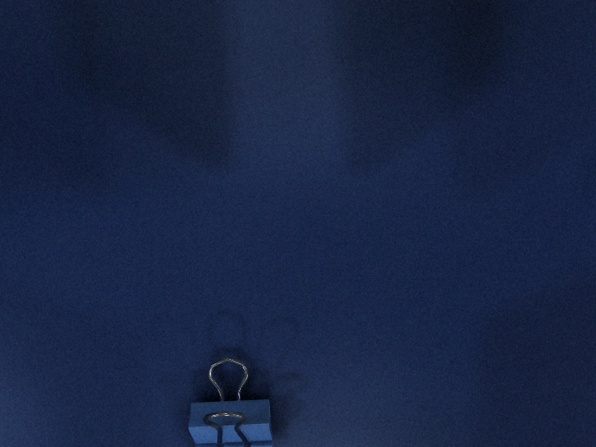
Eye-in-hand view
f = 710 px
Q1. distance camera the point at 116,90
Give it in mm.
A1. Roughly 117 millimeters from the viewpoint.

Q2. Let me know the depth of the point at 193,300. Give it in mm.
A2. It's about 128 millimeters away.

Q3. distance from camera to the blue binder clip located at 203,426? Give it in mm.
A3. Roughly 128 millimeters.

Q4. From the camera, how far is the point at 304,436? Give it in mm.
A4. Looks like 137 millimeters.

Q5. Ranking the point at 277,412 and the point at 124,65 by distance from the camera, which comes out farther?
A5. The point at 277,412 lies farther out.

Q6. The point at 454,203 closer than 200 millimeters to the lens?
A6. Yes.

